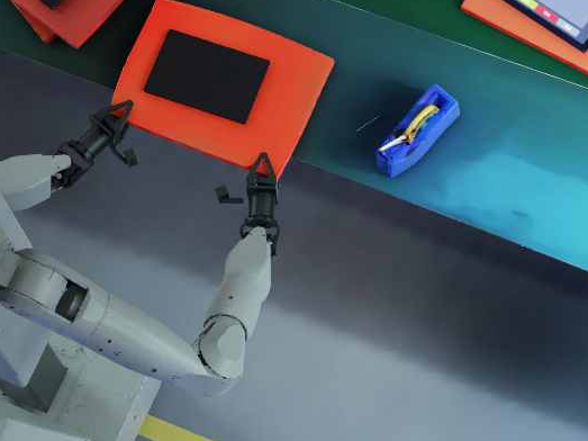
Q: The red slab seen at (x=305, y=75) closer than 10 m to the lens?
A: Yes
Q: Please tell me the depth of the blue tape dispenser seen at (x=396, y=143) as seen from the camera.
A: ~4.4 m
Q: Would you say the surface at (x=179, y=262) or the surface at (x=443, y=179) is farther from the camera?
A: The surface at (x=179, y=262)
Q: which is deeper the surface at (x=35, y=183) or the surface at (x=325, y=329)
A: The surface at (x=325, y=329)
Q: Find the distance between the tablet seen at (x=189, y=84) and the camera.
A: ~4.5 m
